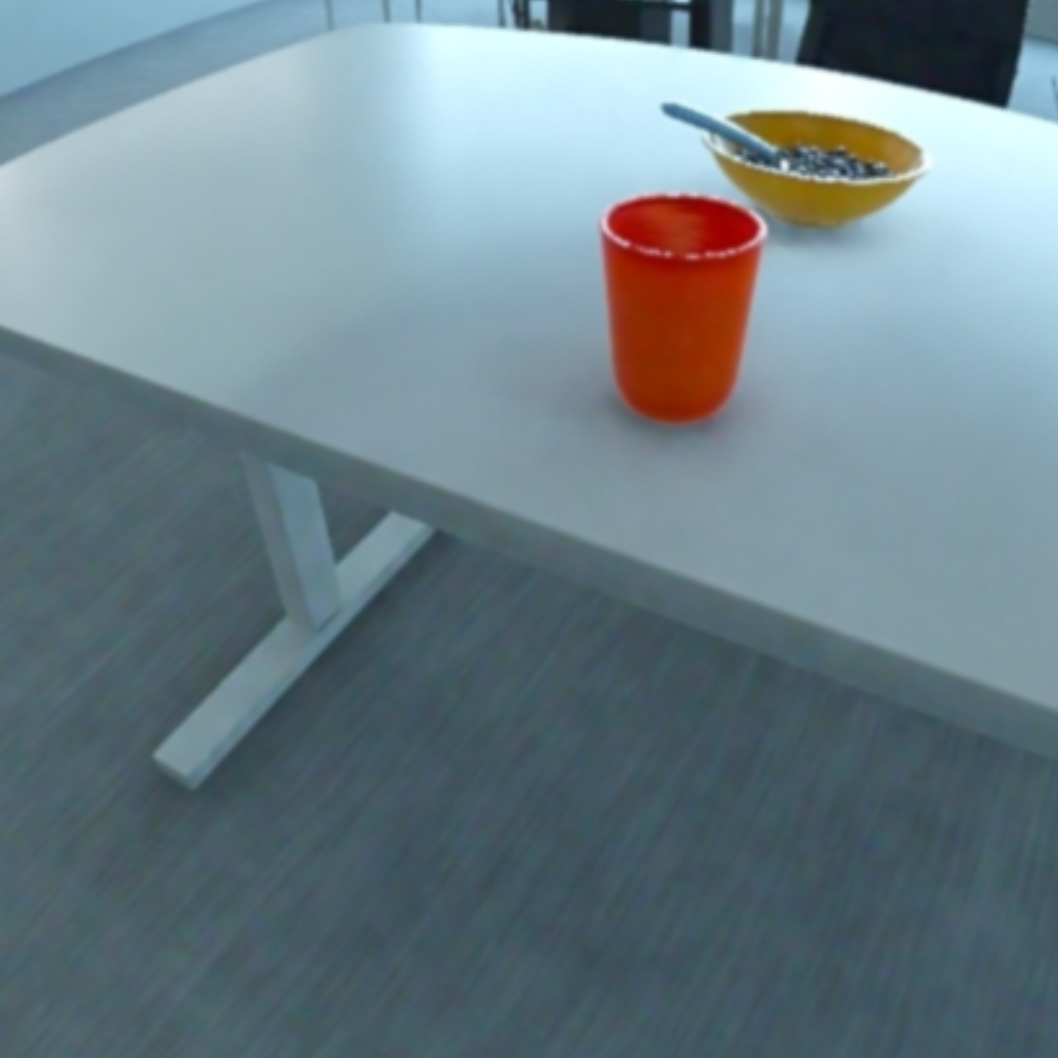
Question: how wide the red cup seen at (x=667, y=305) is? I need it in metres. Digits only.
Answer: 0.060

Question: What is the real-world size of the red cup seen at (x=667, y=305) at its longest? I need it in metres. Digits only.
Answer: 0.103

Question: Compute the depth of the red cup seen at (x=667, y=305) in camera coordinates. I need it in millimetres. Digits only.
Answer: 379

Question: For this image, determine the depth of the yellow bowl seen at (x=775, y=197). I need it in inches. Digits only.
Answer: 22.1

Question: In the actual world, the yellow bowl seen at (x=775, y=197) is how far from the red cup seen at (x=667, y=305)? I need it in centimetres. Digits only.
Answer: 23.0

